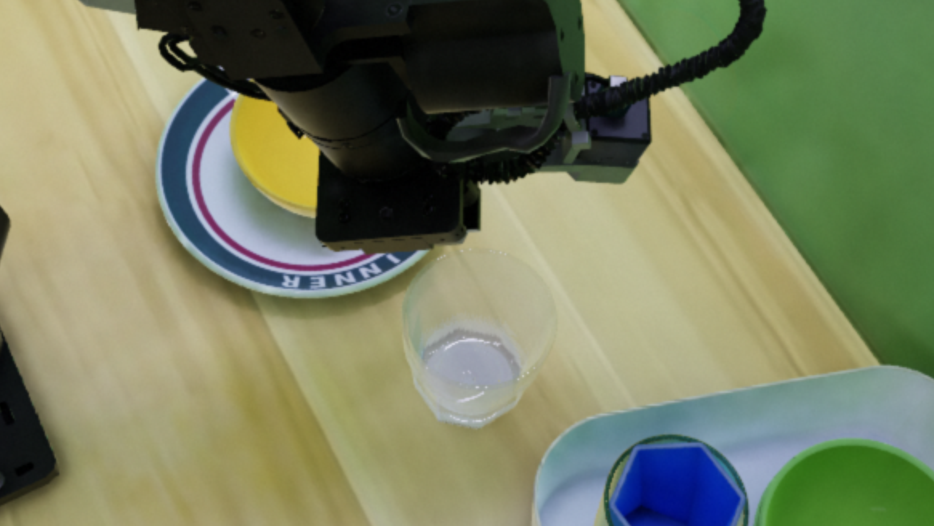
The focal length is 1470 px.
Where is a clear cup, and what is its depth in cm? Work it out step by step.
Location: (508, 335)
Edges: (431, 261), (520, 396)
Span in pixels = √((520 - 431)² + (396 - 261)²) = 162 px
Actual span ≈ 8.9 cm
Depth = focal length · actual span / span in pixels = 1470 · 8.9 / 162 = 80.8 cm
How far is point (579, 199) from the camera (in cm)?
95.4
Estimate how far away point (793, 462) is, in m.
0.800
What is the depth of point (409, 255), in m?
0.889
